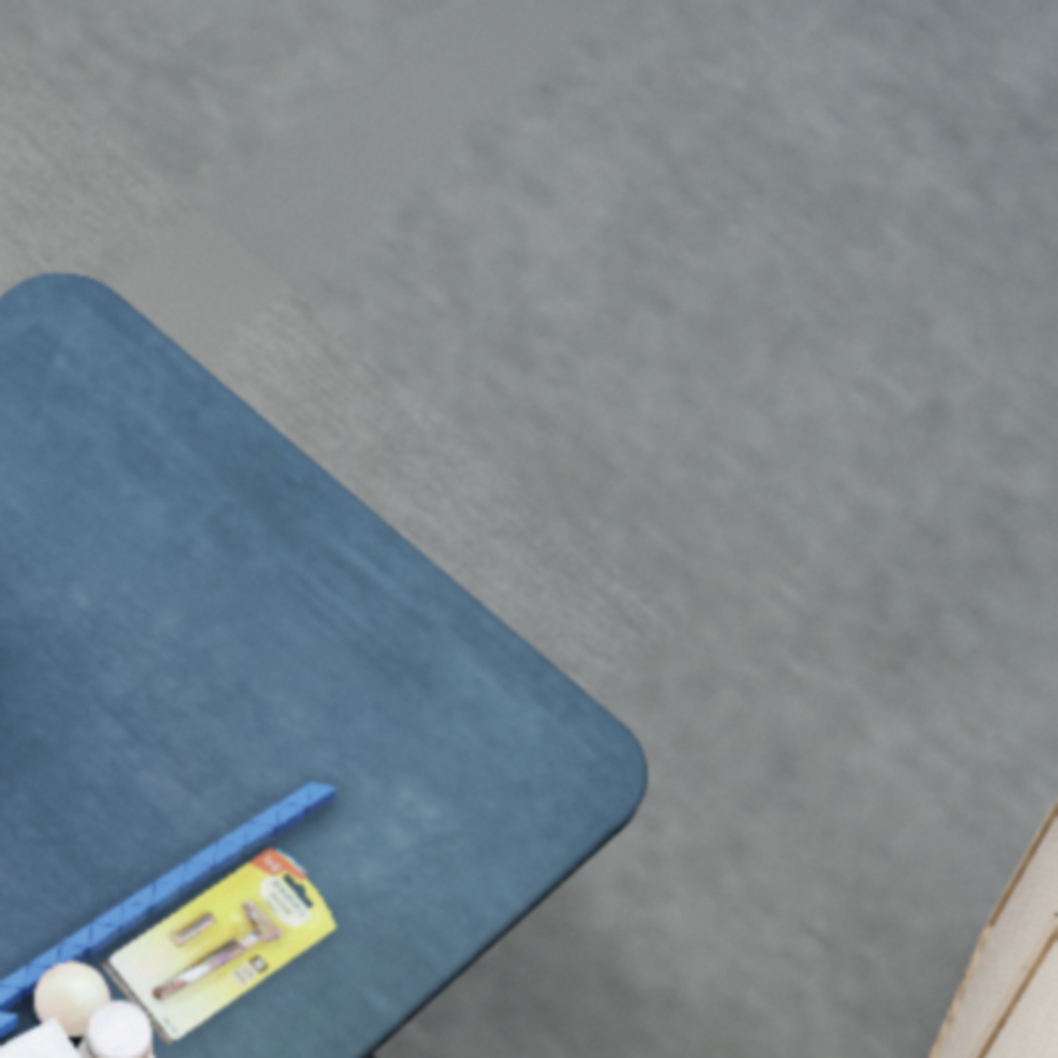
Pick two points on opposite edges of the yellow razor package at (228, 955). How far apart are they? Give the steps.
Physical span ≈ 9.5 cm
Edges: (192, 901), (252, 990)
Span in the image = √((252 − 192)² + (990 − 901)²) = 107 px
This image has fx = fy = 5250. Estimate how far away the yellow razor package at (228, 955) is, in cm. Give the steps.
Depth = focal length × physical span / span in the image = 5250 × 9.5 / 107 = 466.1 cm
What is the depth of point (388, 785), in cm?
458.9
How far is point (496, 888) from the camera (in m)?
4.56
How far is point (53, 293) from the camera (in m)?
4.76
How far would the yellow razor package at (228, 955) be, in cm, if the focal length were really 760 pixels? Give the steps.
Depth = focal length × physical span / span in the image = 760 × 9.5 / 107 = 67.5 cm
